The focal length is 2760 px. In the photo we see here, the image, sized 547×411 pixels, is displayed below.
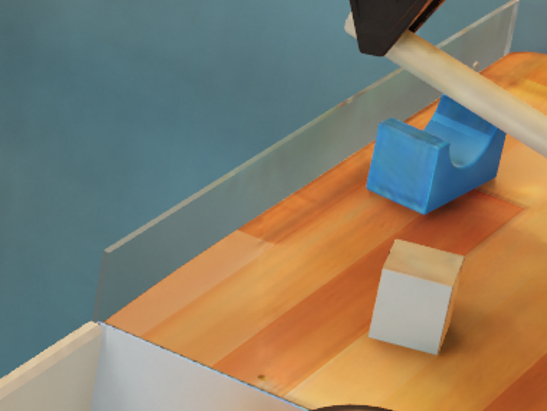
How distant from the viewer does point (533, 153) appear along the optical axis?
4.060 feet

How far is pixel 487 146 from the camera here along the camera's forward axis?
1.184 meters

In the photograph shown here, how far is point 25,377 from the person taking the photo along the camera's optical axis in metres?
0.984

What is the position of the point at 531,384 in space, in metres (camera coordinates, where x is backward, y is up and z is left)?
(-1.042, -0.067, -0.098)

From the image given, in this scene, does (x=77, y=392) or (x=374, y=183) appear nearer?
(x=77, y=392)

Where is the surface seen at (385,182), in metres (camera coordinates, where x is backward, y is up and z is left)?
(-1.163, 0.010, -0.047)

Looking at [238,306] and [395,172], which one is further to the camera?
[395,172]

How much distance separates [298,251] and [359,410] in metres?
0.335

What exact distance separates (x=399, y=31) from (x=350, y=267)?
0.377 ft

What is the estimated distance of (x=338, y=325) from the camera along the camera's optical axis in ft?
3.471

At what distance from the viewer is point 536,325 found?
3.564 feet

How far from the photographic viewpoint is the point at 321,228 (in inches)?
44.54

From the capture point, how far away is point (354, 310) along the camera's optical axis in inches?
42.16

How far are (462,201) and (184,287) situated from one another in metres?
0.166

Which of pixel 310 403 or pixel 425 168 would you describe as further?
pixel 425 168

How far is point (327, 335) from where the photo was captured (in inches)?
41.30

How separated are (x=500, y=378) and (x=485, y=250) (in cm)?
10.9
